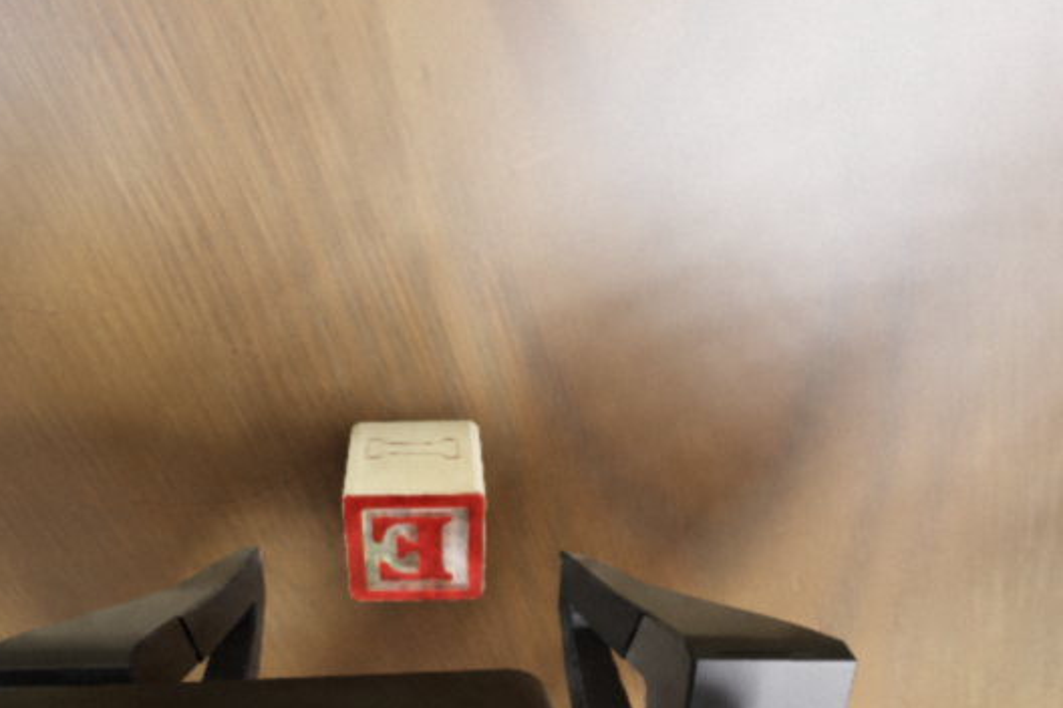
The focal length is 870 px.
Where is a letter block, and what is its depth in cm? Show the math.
Pixel: (435, 550)
Opposite edges: (413, 422), (413, 598)
Size in the image = 598 − 422 = 176 px
Actual size ≈ 4.1 cm
Distance from the camera = focal length × actual size / size in the image = 870 × 4.1 / 176 = 20.3 cm
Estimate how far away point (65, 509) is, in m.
0.221
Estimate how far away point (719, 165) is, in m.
0.174
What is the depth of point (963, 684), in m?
0.255
